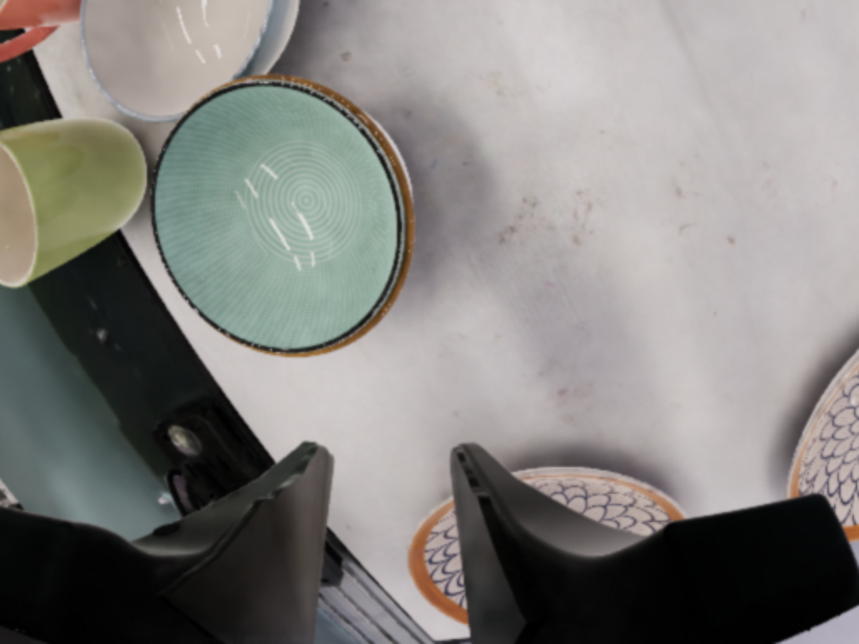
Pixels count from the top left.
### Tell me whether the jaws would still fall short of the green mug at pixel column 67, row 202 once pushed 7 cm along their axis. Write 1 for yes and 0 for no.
1

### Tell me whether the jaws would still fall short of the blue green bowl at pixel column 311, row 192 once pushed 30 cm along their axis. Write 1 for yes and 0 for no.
0

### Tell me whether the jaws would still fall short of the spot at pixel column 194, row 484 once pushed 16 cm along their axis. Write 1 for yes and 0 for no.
0

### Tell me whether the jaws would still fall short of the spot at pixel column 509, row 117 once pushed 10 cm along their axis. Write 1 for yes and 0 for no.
1

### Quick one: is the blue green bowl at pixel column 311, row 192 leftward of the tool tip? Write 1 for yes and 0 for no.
1

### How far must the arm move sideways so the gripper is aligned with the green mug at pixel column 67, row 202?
Close to 6.3 in to the left.

